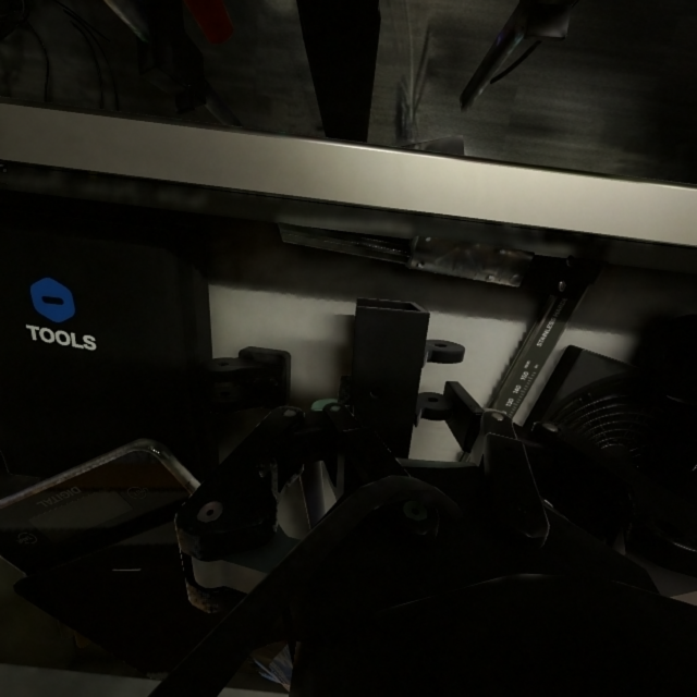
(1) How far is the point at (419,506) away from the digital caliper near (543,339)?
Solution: 153 millimeters
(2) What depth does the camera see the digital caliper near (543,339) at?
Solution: 174 millimeters
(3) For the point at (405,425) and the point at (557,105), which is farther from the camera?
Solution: The point at (557,105)
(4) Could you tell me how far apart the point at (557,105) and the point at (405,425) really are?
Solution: 1123 millimeters
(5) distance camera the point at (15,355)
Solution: 153 millimeters
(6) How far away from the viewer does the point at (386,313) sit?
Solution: 117 millimeters
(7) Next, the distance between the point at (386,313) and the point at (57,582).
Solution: 273 millimeters
